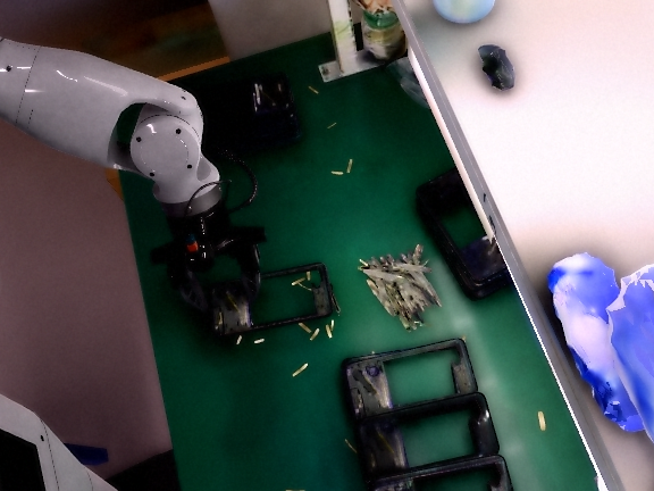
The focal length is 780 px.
the white post at x=334, y=67 depth: 126.8cm
pixel x=478, y=121 depth from viewpoint: 69.1cm
pixel x=281, y=373 distance from lens: 105.8cm
pixel x=631, y=181 vs pixel x=282, y=407 nearer: pixel x=631, y=181
